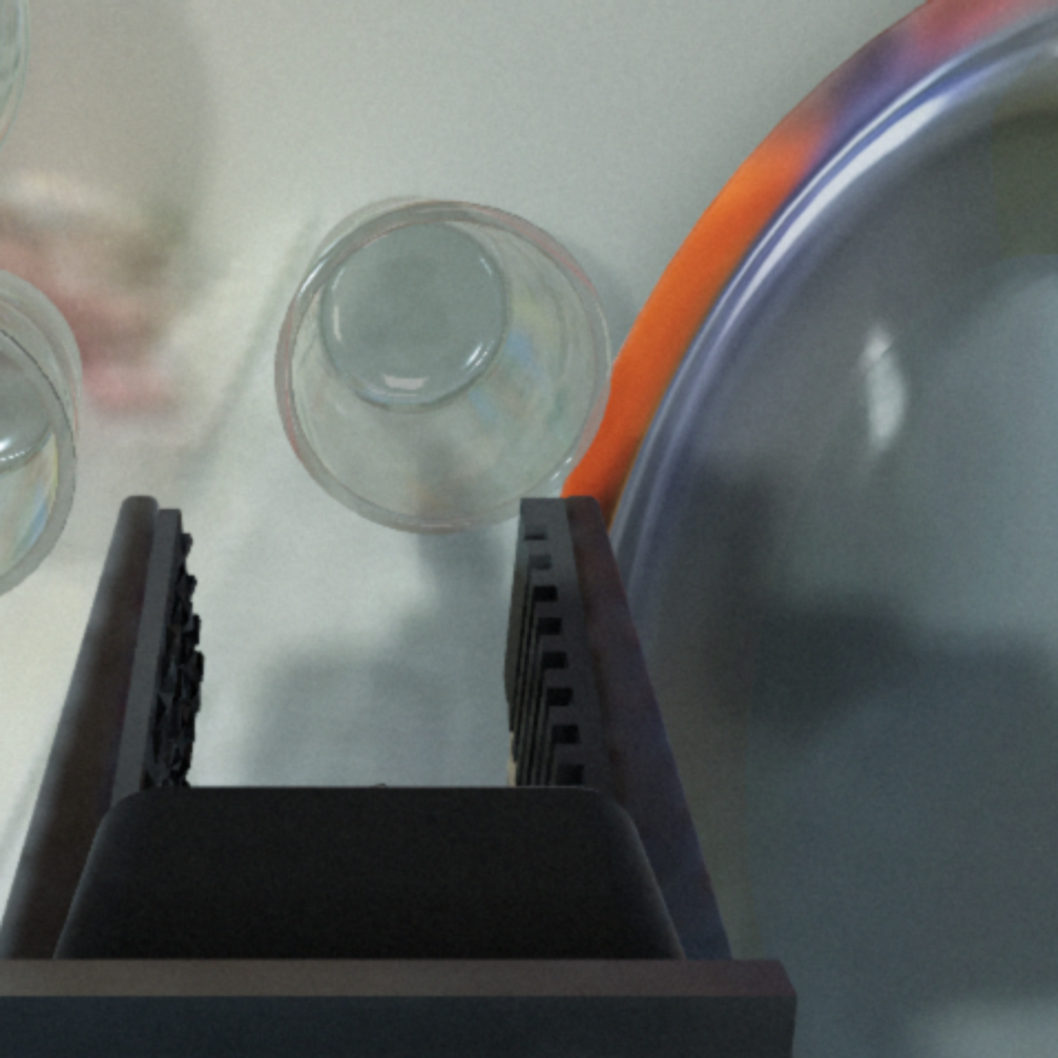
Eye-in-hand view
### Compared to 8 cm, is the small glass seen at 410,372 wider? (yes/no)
no

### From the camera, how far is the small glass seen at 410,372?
around 0.25 m

